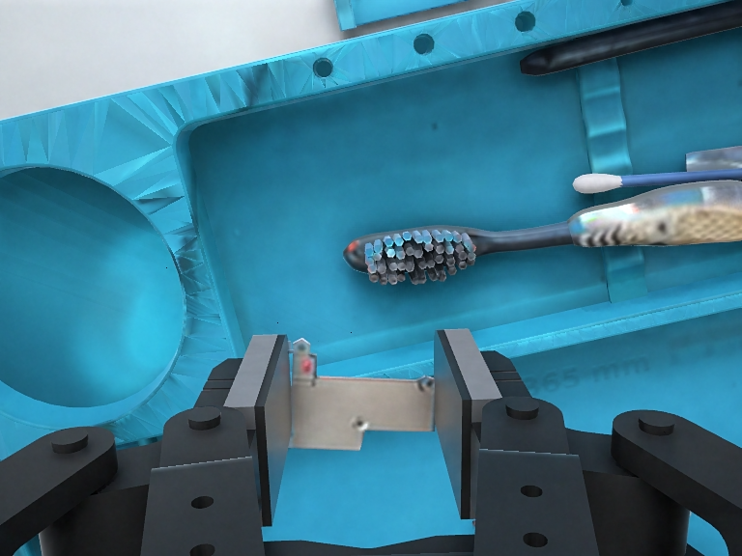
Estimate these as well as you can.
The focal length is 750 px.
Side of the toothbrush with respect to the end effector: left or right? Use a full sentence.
Aligning the TCP with the toothbrush requires a shift to the right.
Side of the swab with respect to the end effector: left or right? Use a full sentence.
Aligning the TCP with the swab requires a shift to the right.
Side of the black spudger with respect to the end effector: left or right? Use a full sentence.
Aligning the TCP with the black spudger requires a shift to the right.
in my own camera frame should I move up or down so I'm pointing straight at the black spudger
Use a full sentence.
Judging by the wrist camera, the tool tip reaches alignment with the black spudger by moving up.
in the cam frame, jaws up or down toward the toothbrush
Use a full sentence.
In my own camera frame, to point at the toothbrush I have to go up.
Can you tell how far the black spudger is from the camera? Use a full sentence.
Measured from the camera, the black spudger is 0.184 metres away.
